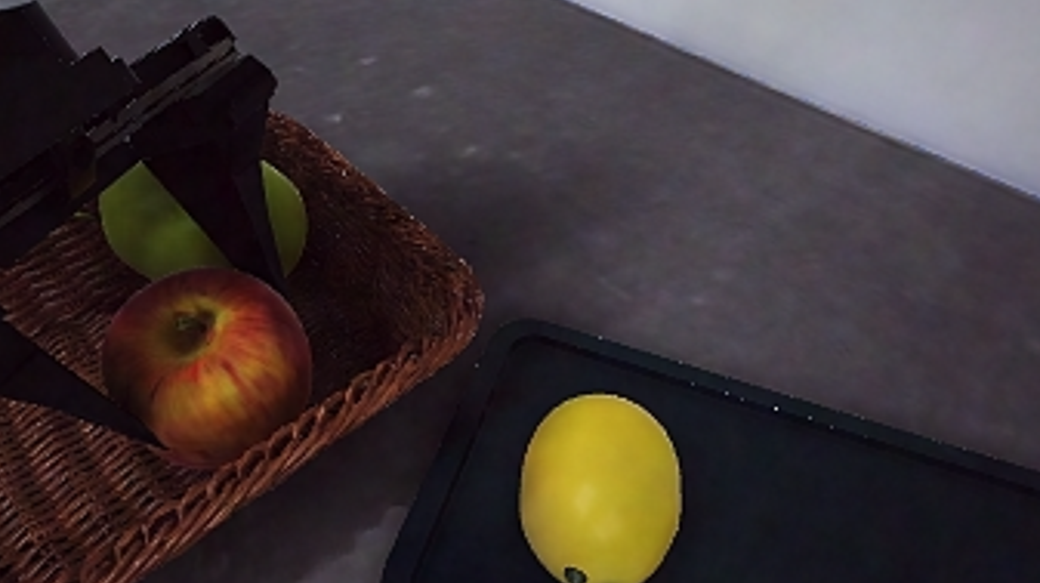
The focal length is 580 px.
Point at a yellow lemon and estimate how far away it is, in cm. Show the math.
Position in the image: (628, 473)
Endpoints: (519, 495), (681, 495)
Size in the image = 681 - 519 = 162 px
Real size ≈ 5.3 cm
Distance = focal length × real size / size in the image = 580 × 5.3 / 162 = 19.0 cm
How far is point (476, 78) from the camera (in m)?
0.445
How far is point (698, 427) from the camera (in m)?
0.262
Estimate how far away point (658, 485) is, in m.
0.187
